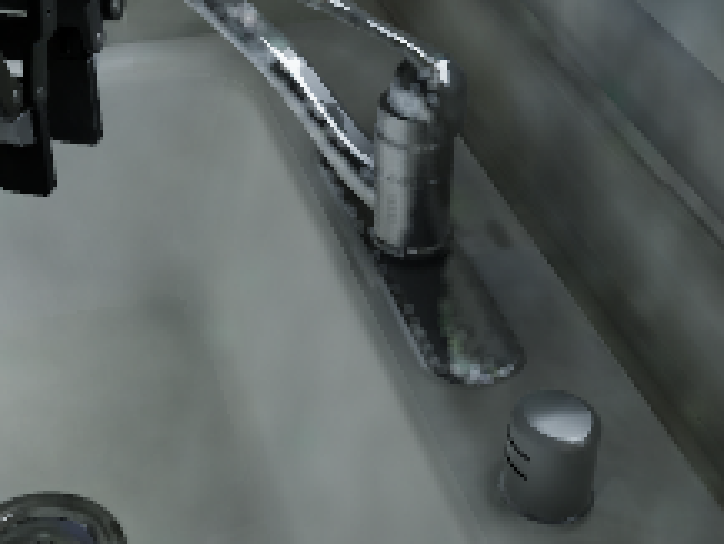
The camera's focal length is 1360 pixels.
The faucet at column 408, row 248 appears at a camera distance of 79.6 cm.
The surface at column 88, row 312 lies at roughly 105.0 cm from the camera.
A string stretched from the faucet at column 408, row 248 to the surface at column 88, row 312 would measure 35.3 cm.
The surface at column 595, row 342 sits 76.0 cm from the camera.
